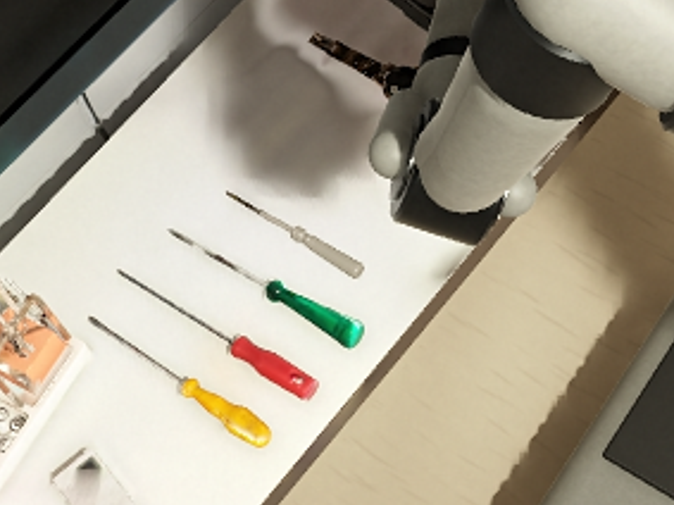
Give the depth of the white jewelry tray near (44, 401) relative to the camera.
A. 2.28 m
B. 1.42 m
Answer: B
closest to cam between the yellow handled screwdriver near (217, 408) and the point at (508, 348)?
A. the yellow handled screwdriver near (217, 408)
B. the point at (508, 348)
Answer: A
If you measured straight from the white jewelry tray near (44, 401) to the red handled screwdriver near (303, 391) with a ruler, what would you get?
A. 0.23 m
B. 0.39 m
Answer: A
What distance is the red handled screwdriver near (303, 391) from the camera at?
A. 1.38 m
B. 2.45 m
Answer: A
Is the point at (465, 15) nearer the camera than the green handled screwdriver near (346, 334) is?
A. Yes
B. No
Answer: A
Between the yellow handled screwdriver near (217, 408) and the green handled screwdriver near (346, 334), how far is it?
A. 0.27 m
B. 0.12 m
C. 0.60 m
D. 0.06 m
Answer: B
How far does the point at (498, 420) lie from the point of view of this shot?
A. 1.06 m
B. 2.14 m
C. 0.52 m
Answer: B
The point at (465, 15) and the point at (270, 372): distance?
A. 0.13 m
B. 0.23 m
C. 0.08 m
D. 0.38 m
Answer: D
